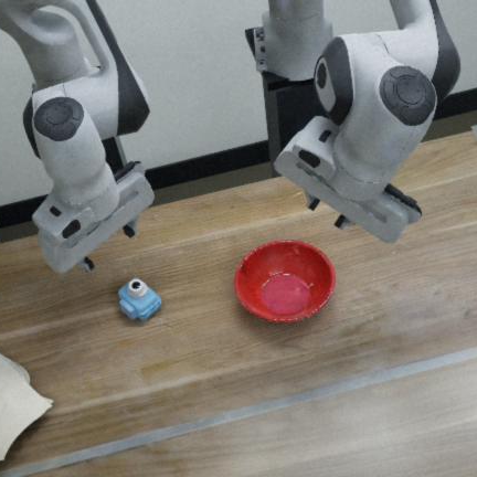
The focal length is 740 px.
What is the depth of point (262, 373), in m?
1.175
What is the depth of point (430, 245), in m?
1.280
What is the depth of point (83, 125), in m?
0.983
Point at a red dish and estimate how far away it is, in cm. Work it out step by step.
Pixel: (294, 265)
Edge pixels: (234, 281), (335, 281)
Apparent span = 335 − 234 = 101 px
Physical span ≈ 16.6 cm
Distance from the camera = focal length × physical span / apparent span = 740 × 16.6 / 101 = 121.6 cm
